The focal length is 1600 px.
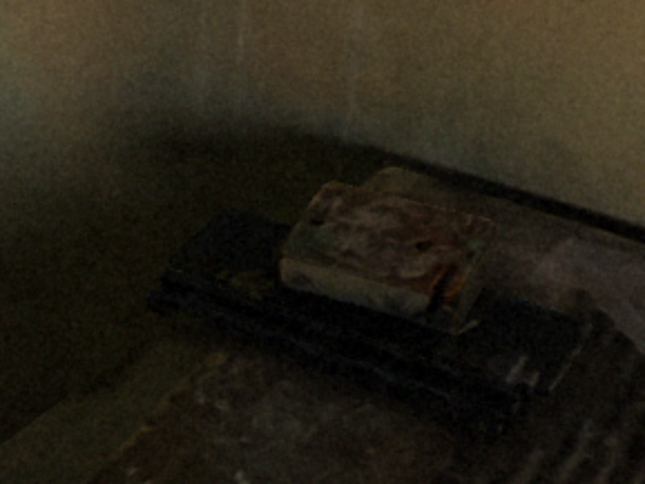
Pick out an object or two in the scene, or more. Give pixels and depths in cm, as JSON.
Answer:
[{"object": "black flat rectangular tray", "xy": [501, 331], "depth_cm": 70.5}, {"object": "worn rectangular block", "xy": [329, 255], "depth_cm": 71.0}]

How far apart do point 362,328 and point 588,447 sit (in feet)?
0.358

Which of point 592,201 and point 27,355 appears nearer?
point 592,201

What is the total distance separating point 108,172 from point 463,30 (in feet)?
0.873

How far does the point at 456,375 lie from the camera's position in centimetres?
67.0

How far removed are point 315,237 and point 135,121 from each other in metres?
0.235

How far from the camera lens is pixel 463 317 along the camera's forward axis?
70.7 cm

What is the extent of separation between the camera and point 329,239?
2.362 ft

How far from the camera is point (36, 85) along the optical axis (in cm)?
94.3

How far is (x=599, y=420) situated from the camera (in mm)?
715

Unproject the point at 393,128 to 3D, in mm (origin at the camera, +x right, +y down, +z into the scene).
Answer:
(37, -59, 834)

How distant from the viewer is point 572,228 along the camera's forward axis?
31.53 inches

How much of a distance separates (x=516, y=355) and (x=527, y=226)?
0.122 meters

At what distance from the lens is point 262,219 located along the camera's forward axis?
772 mm

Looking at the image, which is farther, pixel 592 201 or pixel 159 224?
pixel 159 224

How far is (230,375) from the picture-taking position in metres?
0.685

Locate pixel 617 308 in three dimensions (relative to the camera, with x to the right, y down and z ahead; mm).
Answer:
(138, 31, 762)
